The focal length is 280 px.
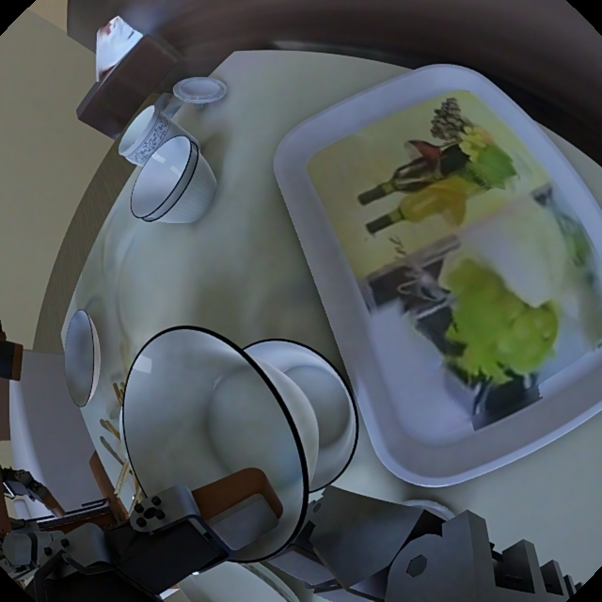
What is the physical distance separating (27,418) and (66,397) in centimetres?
29.0

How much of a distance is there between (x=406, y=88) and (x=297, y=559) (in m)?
0.371

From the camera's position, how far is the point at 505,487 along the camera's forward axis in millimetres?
139

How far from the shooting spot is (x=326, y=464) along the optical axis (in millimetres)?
174

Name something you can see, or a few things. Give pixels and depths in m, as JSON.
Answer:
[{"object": "white tray", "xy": [502, 236], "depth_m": 0.172}, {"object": "white mug lid", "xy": [197, 89], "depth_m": 0.358}, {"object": "white bowl", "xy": [190, 198], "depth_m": 0.275}, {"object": "plate", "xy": [287, 591], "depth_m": 0.169}]

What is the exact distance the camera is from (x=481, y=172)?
18.4 centimetres

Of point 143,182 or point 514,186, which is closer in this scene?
point 514,186

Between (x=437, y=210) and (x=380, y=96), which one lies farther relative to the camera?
(x=380, y=96)

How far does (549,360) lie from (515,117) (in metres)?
0.218

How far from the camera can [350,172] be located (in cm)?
23.7

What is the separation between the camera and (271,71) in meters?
0.329

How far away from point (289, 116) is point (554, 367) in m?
0.375

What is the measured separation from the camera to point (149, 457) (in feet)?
0.398

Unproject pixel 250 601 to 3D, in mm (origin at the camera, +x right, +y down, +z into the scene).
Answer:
(-63, 375, 192)

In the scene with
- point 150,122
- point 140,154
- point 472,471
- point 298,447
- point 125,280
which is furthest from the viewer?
point 125,280

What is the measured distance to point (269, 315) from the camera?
25.3 cm

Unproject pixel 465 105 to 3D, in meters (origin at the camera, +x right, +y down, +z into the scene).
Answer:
(0.165, -0.197, 0.194)

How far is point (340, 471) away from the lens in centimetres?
14.6
